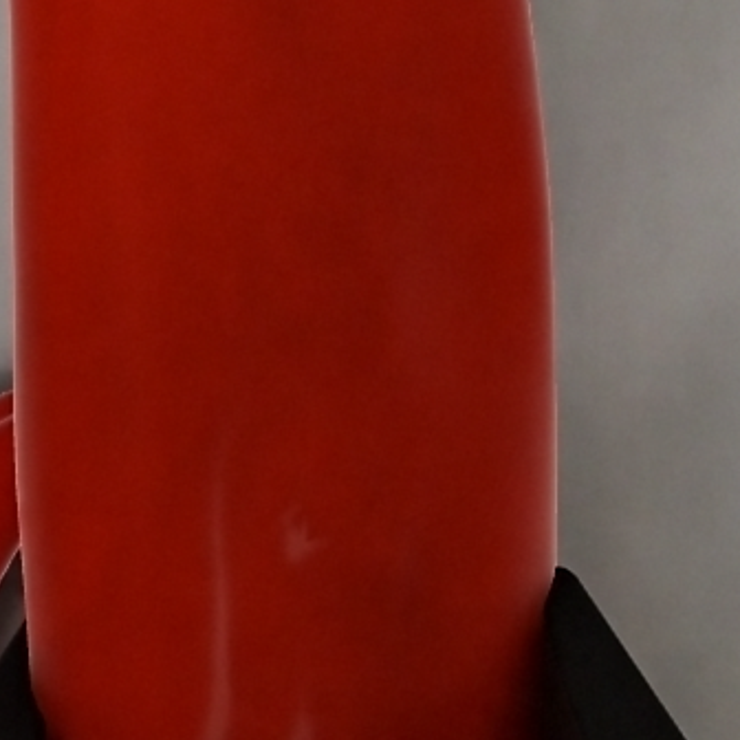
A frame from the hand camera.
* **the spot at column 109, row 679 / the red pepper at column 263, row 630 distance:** 1.0 cm
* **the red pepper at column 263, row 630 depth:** 9.5 cm
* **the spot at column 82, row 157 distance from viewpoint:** 9.6 cm
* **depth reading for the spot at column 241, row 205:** 9.5 cm
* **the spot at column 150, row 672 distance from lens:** 9.4 cm
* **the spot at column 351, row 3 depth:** 10.1 cm
